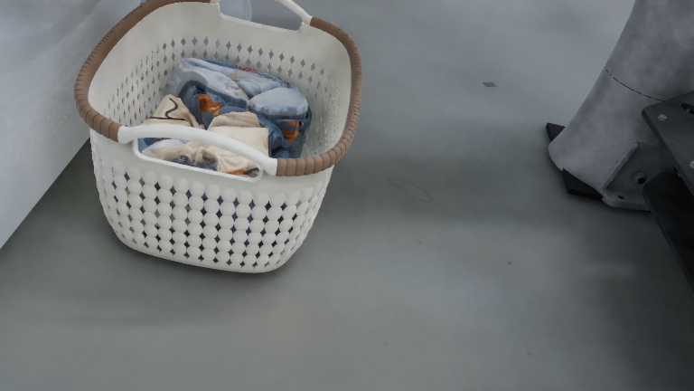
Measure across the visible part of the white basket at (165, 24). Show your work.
Actual size ≈ 21.0 cm
Edge pixels: (90, 136), (354, 136)
Size in the image = 354 - 90 = 264 px
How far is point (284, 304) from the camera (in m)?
0.551
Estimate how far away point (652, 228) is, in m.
0.780
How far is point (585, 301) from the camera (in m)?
0.642
